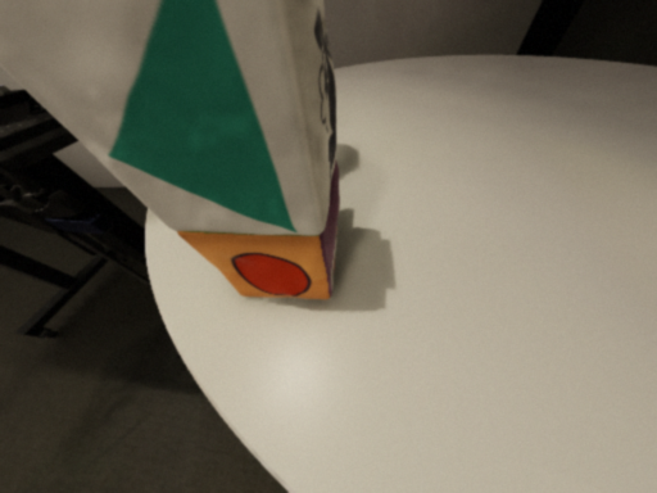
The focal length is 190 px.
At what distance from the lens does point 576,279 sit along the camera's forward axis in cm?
14.2

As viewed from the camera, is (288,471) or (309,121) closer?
(309,121)

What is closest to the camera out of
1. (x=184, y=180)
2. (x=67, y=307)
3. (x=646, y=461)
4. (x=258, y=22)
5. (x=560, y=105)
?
(x=258, y=22)

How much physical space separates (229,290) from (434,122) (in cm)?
39.8

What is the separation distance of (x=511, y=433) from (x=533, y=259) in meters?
0.12

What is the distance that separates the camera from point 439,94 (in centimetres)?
40.7

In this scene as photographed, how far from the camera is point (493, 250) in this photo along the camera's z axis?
0.534 ft

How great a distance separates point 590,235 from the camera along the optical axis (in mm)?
164

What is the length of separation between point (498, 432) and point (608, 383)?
0.234 feet

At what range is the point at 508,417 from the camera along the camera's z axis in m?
0.10

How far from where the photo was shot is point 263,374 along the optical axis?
121 mm

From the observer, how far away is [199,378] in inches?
4.84

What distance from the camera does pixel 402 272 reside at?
15.7 centimetres

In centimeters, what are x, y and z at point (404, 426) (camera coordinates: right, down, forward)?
(4.1, 9.6, 10.2)

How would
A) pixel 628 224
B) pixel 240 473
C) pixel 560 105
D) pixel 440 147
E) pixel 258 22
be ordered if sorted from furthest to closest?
pixel 240 473
pixel 560 105
pixel 440 147
pixel 628 224
pixel 258 22

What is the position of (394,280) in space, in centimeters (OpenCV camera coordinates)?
(5.3, 2.7, 15.4)

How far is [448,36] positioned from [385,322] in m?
1.24

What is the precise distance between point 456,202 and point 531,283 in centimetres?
9.7

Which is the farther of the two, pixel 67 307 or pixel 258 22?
pixel 67 307

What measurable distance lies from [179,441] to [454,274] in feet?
3.35

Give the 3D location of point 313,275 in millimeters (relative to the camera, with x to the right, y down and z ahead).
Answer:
(-9, 17, 112)

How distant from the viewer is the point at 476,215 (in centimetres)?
18.9

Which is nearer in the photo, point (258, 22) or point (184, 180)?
point (258, 22)
